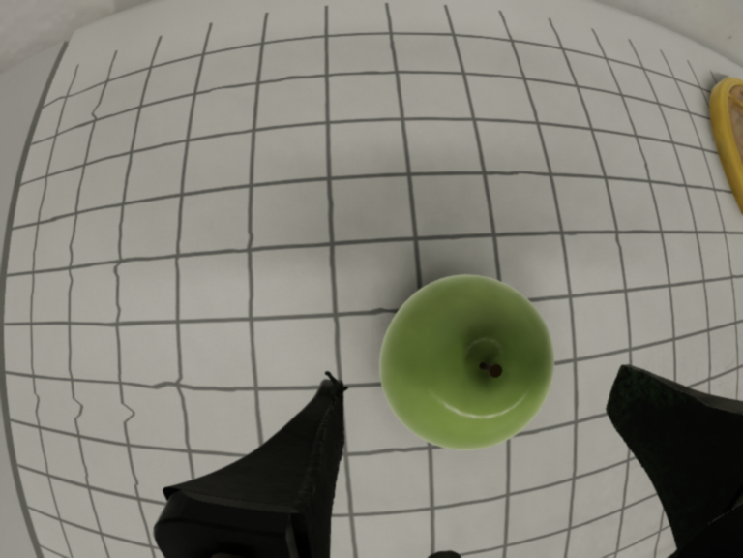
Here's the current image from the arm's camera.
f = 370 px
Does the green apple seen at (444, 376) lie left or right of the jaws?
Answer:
left
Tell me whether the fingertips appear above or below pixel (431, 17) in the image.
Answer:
below
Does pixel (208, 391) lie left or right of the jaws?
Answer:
left
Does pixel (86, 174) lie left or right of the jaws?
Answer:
left
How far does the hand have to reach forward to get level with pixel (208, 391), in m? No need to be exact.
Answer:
around 0.07 meters
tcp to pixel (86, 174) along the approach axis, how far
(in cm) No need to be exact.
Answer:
around 13 centimeters
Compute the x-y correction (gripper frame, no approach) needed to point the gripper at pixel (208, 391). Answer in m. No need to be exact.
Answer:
left 0.13 meters, then down 0.05 meters
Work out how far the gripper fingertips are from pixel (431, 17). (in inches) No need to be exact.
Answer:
around 11 inches
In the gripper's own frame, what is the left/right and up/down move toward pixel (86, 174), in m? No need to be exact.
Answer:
left 0.25 meters, then up 0.09 meters
